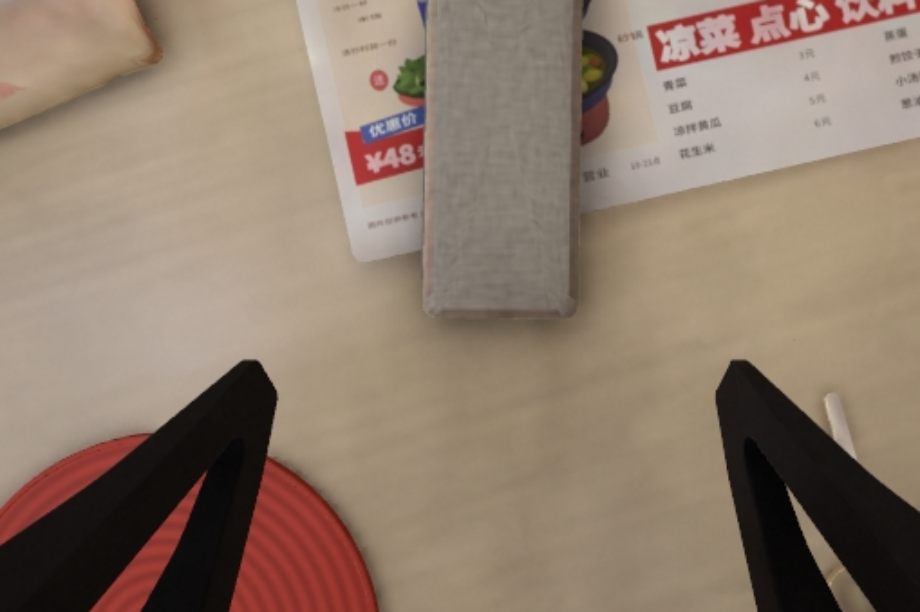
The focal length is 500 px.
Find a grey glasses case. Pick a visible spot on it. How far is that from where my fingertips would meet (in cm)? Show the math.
Where the fingertips would meet: pixel (495, 376), depth ~ 10.8 cm
Grey glasses case: pixel (532, 116), depth ~ 18.4 cm
Forward = object depth - fingertip depth = 18.4 - 10.8 = 7.6 cm
Right of the fingertips ~ 1.1 cm
Down from the fingertips ~ -8.0 cm
Straight-line distance = sqrt(forward**2 + right**2 + down**2) = sqrt(7.6**2 + 1.1**2 + (-8.0)**2) = 11.1 cm
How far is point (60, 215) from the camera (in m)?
0.211
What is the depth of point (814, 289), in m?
0.212
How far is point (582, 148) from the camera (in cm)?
21.1
